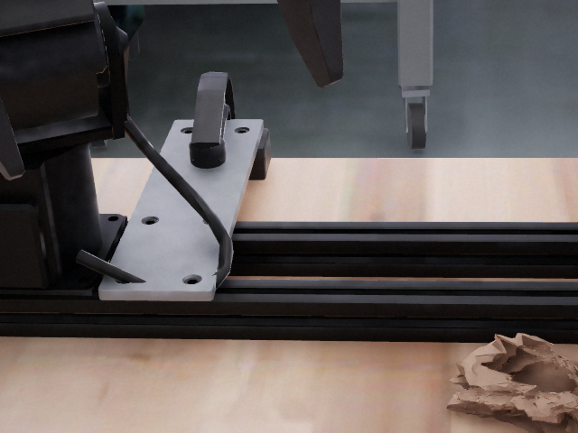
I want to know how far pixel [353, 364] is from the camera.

approx. 539 mm

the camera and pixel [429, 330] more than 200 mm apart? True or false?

true

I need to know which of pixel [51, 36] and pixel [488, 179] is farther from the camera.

pixel [488, 179]

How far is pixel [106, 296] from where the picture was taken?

approx. 555 mm

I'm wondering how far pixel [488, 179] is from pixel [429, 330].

approx. 165 mm

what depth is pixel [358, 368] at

approx. 536 mm

